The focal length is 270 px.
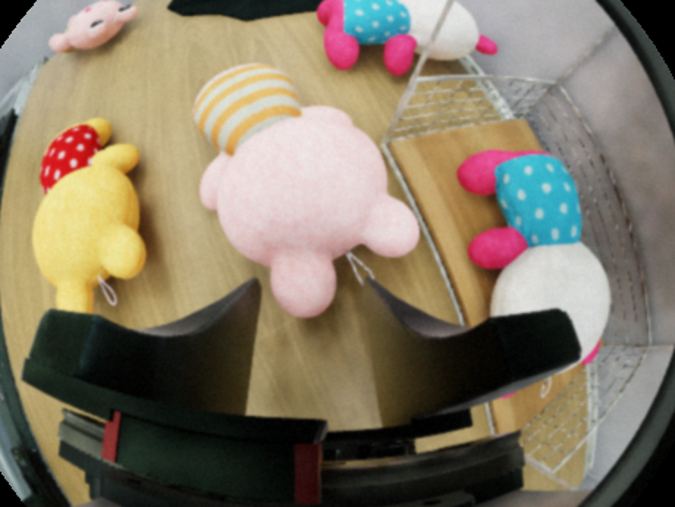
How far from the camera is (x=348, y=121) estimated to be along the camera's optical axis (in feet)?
0.626

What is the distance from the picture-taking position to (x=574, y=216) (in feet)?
0.450

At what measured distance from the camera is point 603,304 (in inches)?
4.68

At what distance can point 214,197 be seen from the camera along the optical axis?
0.175m

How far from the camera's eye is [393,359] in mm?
89

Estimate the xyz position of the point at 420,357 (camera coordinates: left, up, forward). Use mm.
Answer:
(-22, -27, 64)

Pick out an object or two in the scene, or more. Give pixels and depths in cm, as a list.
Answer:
- wooden shelf [424, 155]: 20.3 cm
- pink stuffed toy [288, 177]: 12.4 cm
- yellow stuffed toy [74, 227]: 11.5 cm

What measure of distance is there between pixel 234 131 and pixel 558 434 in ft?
1.454

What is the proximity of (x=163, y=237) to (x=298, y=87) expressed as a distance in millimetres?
188

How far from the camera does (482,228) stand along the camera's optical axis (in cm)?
19.9

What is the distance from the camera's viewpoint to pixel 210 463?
2.2cm

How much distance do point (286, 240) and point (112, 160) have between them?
0.601 feet

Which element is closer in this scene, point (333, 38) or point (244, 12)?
point (333, 38)

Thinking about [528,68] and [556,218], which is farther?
[528,68]

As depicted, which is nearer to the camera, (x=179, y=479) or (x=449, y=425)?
(x=179, y=479)

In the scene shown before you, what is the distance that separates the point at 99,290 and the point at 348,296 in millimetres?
228

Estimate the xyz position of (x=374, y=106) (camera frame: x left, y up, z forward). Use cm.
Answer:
(-3.7, 14.1, 23.1)

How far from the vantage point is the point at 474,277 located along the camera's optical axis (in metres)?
0.192
